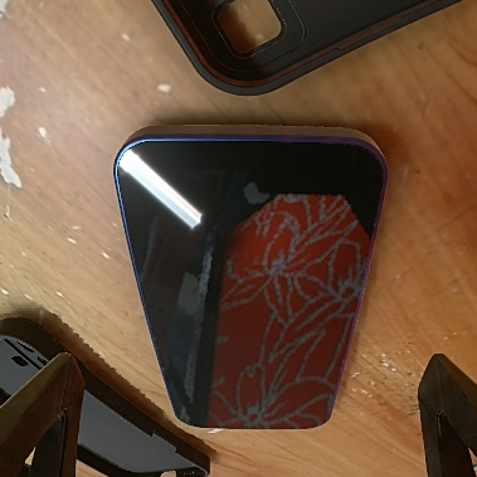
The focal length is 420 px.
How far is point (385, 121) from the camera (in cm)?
11.0
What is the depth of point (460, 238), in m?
0.132
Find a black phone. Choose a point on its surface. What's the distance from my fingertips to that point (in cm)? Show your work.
Where the fingertips would meet: pixel (248, 383), depth ≈ 9.9 cm
Black phone: pixel (266, 237), depth ≈ 11.5 cm
Forward = object depth − fingertip depth = 11.5 − 9.9 = 1.6 cm
Right of the fingertips ≈ 0.4 cm
Down from the fingertips ≈ -3.6 cm
Distance = √(forward² + right² + down²) = √(1.6² + 0.4² + (-3.6)²) = 4.0 cm
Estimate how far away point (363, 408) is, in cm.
18.8
